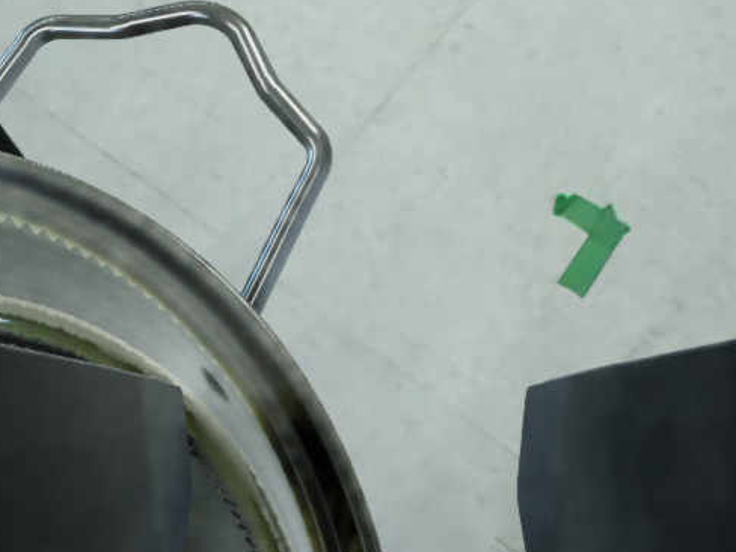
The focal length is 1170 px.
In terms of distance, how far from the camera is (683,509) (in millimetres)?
53

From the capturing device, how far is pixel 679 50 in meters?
0.954

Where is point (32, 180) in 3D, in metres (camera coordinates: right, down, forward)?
(-0.030, -0.009, 0.103)

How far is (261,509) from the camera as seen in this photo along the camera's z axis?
0.121m

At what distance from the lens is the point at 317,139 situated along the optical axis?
4.32 inches

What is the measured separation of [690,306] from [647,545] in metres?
0.850

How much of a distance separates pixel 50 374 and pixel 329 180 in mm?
863

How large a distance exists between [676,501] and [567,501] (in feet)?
0.072

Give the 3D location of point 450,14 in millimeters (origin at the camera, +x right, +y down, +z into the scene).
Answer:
(69, -220, 967)

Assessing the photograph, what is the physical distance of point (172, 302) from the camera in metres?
0.100

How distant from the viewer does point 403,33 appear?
960mm

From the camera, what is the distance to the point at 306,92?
94.1 centimetres

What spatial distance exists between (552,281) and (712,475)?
84.5cm

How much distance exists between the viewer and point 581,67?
0.949 m

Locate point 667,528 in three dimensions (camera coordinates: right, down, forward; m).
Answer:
(0.014, 0.012, 0.055)

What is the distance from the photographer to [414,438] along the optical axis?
2.767 ft
